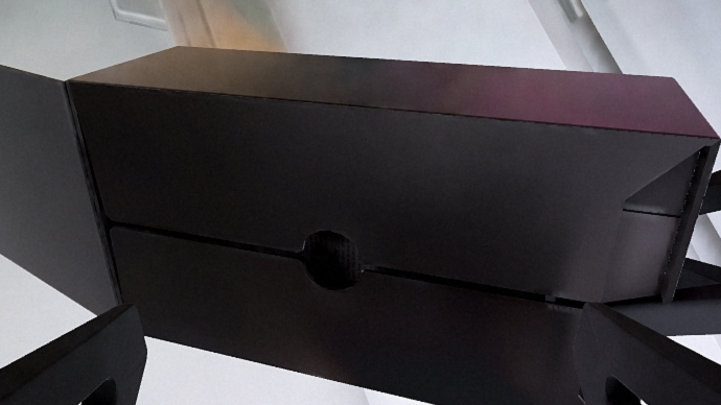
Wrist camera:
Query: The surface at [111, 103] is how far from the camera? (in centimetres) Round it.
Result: 17
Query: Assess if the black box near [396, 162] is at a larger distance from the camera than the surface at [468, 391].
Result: no
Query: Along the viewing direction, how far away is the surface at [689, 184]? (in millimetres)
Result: 129
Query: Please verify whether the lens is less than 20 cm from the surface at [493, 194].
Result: yes
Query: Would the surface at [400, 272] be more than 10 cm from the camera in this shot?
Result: yes
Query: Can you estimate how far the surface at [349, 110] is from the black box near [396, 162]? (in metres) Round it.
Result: 0.02
